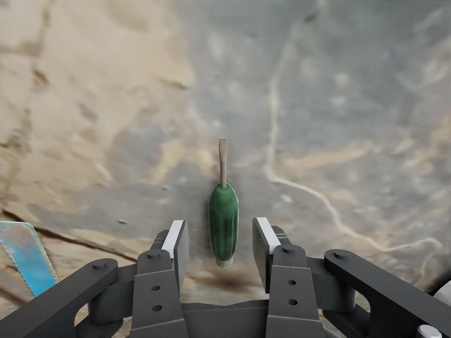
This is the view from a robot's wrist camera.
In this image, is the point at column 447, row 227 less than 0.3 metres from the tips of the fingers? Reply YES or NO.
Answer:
YES.
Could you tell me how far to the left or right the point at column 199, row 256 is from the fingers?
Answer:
Left 0.014 metres.
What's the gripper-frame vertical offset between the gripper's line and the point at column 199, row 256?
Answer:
Down 0.030 metres.
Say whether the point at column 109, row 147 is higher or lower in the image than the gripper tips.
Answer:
Higher.
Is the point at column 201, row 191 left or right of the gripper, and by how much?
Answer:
Left 0.010 metres.
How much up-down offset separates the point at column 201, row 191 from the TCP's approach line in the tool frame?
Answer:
Up 0.024 metres.
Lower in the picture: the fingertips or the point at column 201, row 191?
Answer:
The fingertips.
